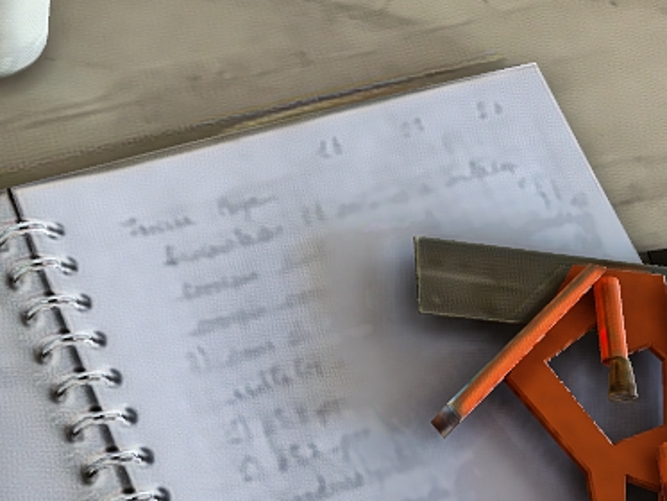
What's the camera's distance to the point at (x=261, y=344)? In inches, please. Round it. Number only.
16
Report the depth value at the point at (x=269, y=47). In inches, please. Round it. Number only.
19
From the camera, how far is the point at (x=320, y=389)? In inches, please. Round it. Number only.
16
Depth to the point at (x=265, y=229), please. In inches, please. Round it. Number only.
17
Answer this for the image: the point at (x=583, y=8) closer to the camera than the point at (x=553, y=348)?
no
